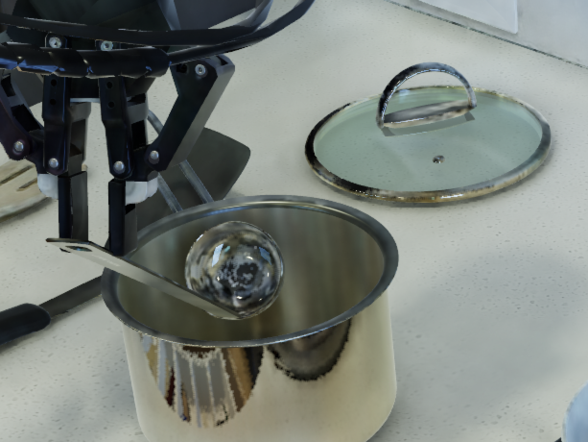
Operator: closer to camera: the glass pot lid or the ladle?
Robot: ladle
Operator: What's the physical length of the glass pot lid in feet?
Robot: 0.6
